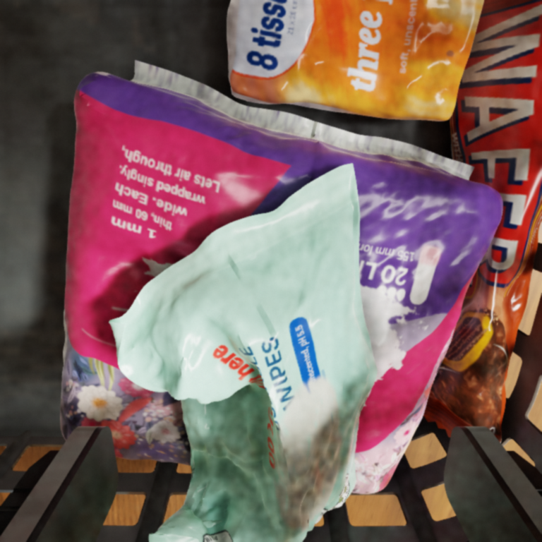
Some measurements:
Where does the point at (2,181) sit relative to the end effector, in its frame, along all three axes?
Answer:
Left 11.5 centimetres; up 6.0 centimetres; forward 7.9 centimetres
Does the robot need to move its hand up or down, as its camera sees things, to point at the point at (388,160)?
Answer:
Up
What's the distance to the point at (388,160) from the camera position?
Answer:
11.9 centimetres
